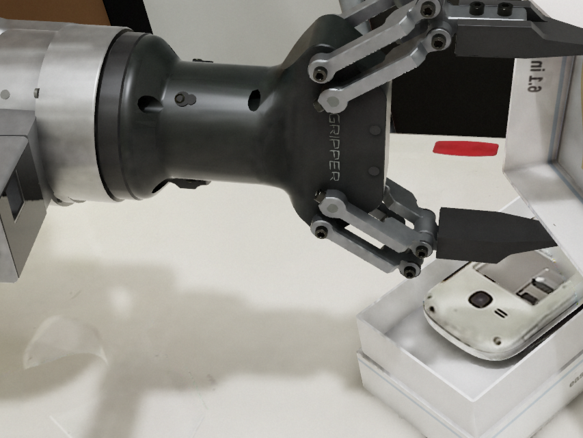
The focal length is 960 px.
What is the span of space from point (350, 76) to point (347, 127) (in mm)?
23

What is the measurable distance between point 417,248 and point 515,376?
94 millimetres

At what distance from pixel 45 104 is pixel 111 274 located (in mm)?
291

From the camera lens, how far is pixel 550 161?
44.4 cm

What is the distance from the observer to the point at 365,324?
491mm

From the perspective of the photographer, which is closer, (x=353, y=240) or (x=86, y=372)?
(x=353, y=240)

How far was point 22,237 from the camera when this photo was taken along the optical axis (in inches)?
14.06

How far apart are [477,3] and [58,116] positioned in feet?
0.539

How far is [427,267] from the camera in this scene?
1.698 ft

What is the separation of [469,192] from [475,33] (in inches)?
12.38

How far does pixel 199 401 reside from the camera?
54.6cm

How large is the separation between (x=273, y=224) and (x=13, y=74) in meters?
0.303

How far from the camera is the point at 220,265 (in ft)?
2.089

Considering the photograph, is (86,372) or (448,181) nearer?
(86,372)

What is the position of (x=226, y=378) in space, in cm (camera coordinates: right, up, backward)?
(-3.8, -9.3, -55.6)

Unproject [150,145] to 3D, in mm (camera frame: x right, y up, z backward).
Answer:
(-56, 29, -379)

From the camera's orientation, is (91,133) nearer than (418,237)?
Yes

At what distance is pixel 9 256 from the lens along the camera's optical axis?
0.347m

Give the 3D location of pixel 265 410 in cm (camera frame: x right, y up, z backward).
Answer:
(-1.4, -10.6, -53.2)

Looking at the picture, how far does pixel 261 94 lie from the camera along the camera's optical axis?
1.226ft

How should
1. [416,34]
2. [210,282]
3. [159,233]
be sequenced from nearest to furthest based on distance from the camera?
1. [416,34]
2. [210,282]
3. [159,233]

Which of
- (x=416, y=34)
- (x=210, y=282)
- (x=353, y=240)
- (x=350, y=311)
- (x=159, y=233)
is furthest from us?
(x=159, y=233)

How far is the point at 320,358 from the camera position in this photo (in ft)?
1.822
